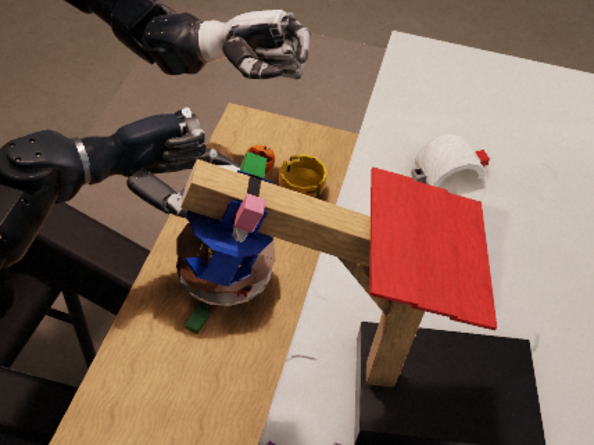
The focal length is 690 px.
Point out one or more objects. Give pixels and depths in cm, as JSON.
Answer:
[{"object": "curved white cover", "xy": [453, 158], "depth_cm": 95.7}, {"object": "pink block-handled pin", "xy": [253, 216], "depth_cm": 50.9}, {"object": "bracket", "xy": [225, 257], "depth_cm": 55.5}, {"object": "stand", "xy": [412, 394], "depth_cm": 73.6}]

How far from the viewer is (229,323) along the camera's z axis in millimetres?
922

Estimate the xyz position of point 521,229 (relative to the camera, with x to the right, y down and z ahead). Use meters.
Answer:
(0.303, 0.009, 0.947)

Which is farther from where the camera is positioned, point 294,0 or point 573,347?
point 294,0

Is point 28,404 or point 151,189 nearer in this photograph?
point 151,189

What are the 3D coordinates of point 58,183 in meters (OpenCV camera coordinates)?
(-0.262, -0.043, 0.753)

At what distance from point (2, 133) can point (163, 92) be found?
505 mm

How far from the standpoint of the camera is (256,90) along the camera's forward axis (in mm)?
2242

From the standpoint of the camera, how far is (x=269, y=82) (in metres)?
2.273

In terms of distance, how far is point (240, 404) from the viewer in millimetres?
852

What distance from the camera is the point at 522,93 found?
113.2cm

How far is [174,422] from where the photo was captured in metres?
0.831

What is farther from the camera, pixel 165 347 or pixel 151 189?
pixel 165 347

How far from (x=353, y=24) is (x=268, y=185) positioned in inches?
82.71

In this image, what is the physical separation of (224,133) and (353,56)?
53.23 inches

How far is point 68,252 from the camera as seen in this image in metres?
1.104

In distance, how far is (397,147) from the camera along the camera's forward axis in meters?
1.031

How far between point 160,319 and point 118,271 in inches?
8.35
